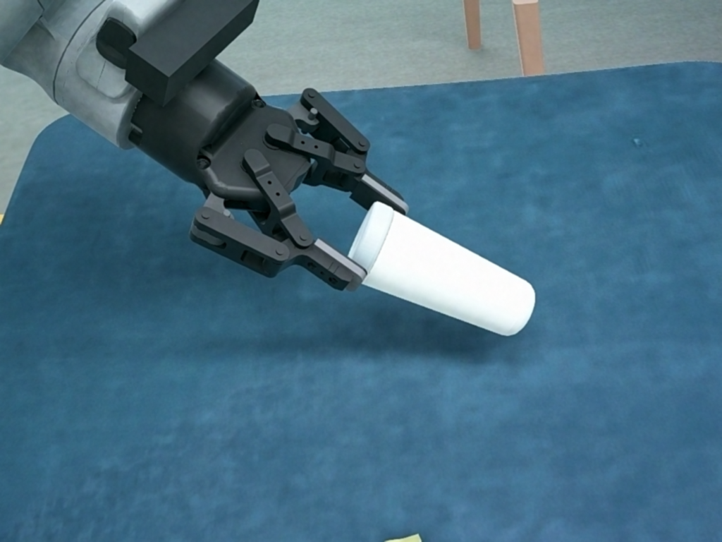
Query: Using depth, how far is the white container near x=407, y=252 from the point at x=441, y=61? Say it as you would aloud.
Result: one hundred sixty-seven centimetres
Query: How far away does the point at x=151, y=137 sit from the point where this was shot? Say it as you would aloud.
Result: forty-four centimetres
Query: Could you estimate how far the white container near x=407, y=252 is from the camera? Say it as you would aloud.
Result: forty-five centimetres
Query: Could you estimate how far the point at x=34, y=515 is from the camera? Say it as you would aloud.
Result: forty-seven centimetres
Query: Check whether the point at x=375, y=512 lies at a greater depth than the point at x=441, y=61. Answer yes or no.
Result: no
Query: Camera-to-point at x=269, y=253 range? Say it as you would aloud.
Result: forty-three centimetres
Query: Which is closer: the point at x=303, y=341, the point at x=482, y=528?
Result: the point at x=482, y=528
